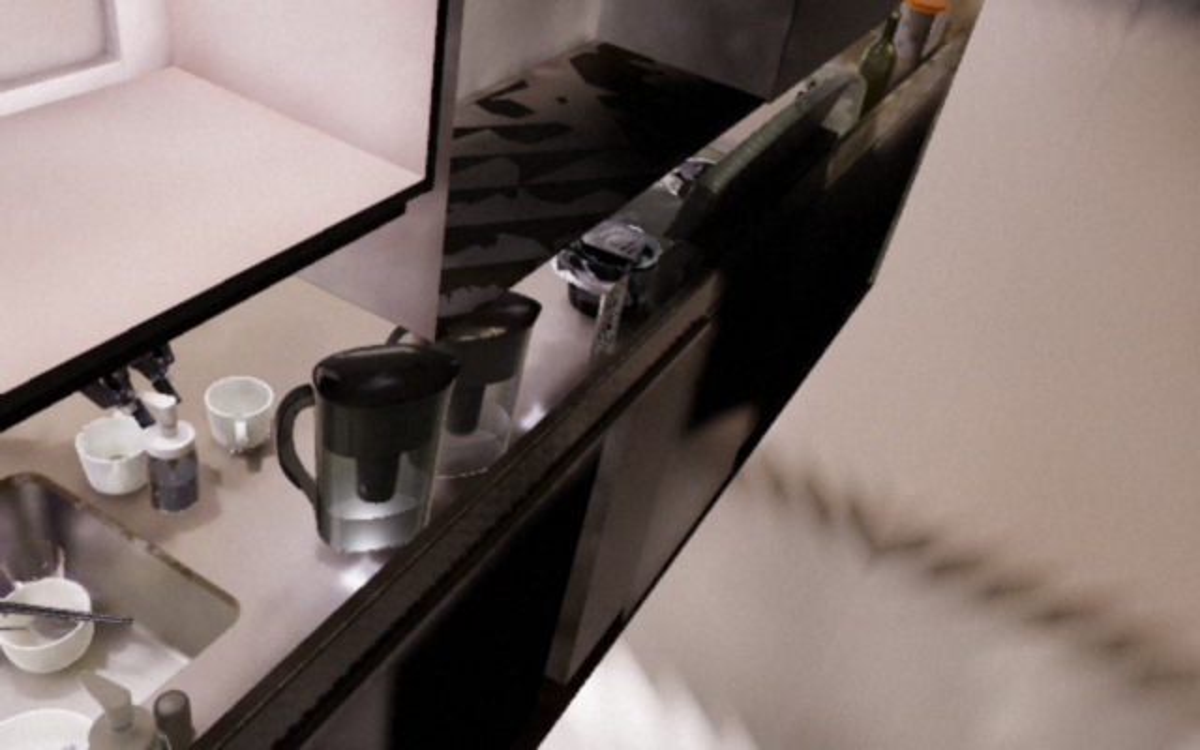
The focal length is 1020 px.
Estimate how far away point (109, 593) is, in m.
1.404
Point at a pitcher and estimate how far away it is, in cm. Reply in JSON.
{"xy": [402, 449], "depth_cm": 123.7}
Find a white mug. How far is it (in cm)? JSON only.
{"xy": [237, 420], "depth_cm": 138.8}
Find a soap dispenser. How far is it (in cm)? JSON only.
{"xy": [177, 495], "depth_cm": 129.7}
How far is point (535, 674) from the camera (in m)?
2.072
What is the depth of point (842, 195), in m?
2.749
